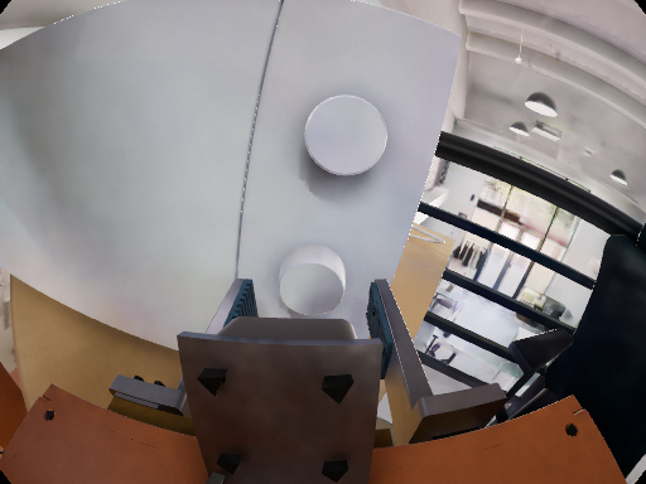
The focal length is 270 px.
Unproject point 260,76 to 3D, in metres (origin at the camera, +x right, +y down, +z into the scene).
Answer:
(-0.030, -0.079, 0.111)

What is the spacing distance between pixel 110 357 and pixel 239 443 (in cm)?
23.2

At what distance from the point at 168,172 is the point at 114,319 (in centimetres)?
14.7

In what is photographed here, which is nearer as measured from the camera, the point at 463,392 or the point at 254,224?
the point at 463,392

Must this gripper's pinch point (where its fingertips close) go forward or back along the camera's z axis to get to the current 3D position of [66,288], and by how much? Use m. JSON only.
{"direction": "forward", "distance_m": 0.036}

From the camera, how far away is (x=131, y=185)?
0.433ft

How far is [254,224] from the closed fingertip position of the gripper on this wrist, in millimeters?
50

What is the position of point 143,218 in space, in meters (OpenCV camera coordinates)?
(-0.109, -0.014, 0.140)

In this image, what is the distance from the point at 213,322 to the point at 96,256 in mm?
138

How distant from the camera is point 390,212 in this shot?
13.9 centimetres

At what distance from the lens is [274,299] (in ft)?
0.532

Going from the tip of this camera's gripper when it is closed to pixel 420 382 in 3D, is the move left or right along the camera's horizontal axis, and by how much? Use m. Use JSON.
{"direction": "right", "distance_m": 0.036}

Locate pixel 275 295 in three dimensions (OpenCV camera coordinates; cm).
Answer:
(-2.9, 3.2, 16.1)

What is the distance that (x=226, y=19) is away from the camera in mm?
97

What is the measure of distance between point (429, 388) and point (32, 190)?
0.291 meters

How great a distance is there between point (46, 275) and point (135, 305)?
12.4 cm

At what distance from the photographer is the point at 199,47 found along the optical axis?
102 millimetres

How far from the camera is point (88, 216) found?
0.456 feet

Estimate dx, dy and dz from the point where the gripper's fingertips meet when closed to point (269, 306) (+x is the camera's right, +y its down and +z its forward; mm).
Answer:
(-27, 12, 34)

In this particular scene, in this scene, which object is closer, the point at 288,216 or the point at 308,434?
the point at 308,434

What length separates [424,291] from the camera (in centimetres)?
39.2

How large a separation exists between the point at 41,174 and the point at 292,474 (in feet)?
0.815

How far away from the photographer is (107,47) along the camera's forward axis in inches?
3.73

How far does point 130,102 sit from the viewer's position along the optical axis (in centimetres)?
11.2

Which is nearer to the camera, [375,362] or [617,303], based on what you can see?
[375,362]

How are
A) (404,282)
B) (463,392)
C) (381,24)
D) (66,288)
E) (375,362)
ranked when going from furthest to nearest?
(404,282) > (66,288) > (381,24) > (463,392) > (375,362)

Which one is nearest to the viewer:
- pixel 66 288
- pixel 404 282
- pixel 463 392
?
pixel 463 392
